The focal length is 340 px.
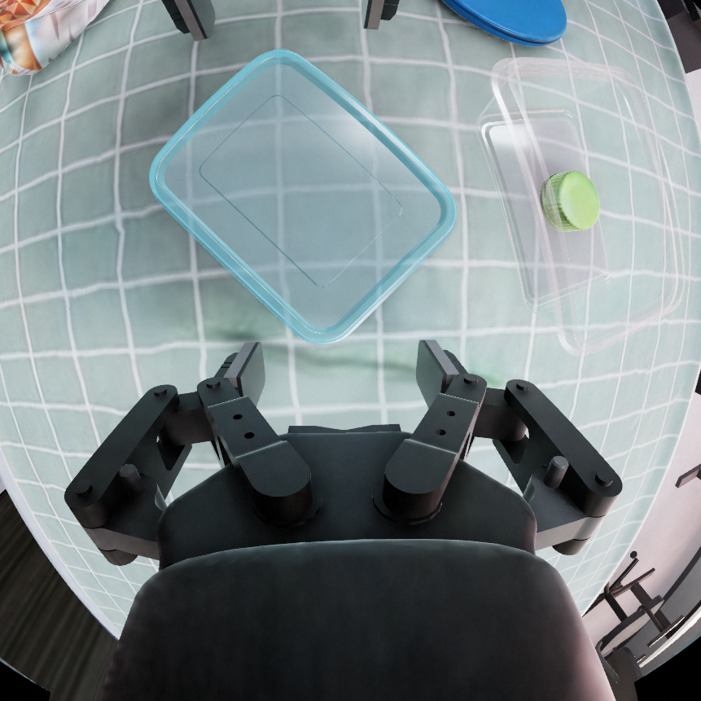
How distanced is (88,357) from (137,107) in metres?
0.154

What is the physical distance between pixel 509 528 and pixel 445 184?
16.0cm

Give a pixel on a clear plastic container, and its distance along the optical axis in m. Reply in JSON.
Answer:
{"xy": [642, 238], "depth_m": 0.142}

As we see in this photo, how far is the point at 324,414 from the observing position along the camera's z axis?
0.187 metres

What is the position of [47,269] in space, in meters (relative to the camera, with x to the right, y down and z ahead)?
(-0.192, -0.050, 0.148)

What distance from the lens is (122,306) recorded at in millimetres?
161

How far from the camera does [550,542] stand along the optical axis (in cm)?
6.4

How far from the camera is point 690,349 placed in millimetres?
204

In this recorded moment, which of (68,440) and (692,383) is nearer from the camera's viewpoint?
(68,440)

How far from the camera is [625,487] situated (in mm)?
240

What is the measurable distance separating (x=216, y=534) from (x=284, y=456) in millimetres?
22

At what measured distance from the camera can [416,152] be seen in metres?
0.151

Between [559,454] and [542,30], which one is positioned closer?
[559,454]

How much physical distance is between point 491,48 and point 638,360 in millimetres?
249

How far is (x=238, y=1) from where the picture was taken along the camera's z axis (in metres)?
0.114

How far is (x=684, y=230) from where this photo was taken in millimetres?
174

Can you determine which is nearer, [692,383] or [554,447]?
[554,447]

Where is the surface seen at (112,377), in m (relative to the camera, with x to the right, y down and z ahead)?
(-0.146, 0.018, 0.171)
